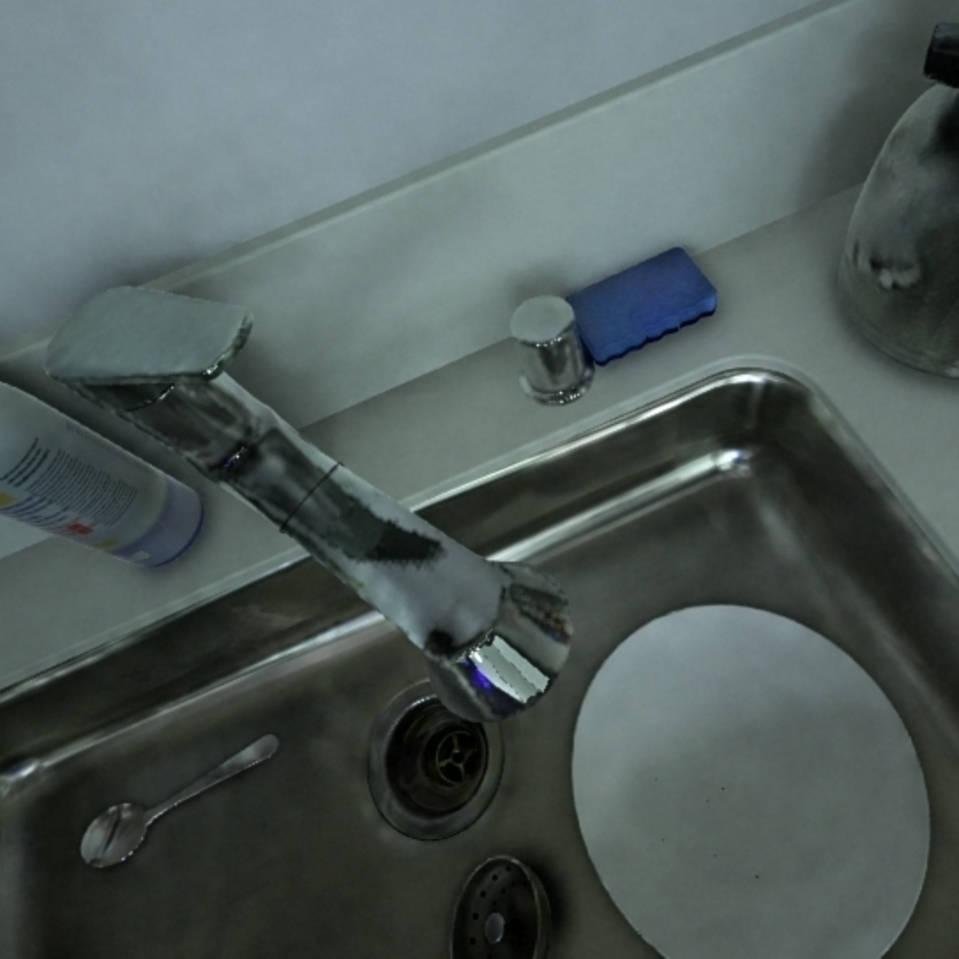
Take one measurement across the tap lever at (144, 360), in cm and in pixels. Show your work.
Physical span: about 5.7 cm
Edge pixels: (136, 406), (158, 291)
Span in pixels = sqrt((158 - 136)^2 + (406 - 291)^2) = 117 px
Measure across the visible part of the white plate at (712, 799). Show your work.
Physical span: about 23.2 cm
Edge pixels: (572, 781), (923, 781)
Span in pixels = 923 - 572 = 351 px
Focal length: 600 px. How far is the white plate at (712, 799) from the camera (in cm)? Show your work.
Distance = focal length * physical span / span in pixels = 600 * 23.2 / 351 = 39.7 cm
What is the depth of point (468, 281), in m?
0.412
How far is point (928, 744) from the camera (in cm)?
41.7
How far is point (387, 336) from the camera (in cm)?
42.4
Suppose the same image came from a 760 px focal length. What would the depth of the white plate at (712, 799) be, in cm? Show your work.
Distance = focal length * physical span / span in pixels = 760 * 23.2 / 351 = 50.2 cm
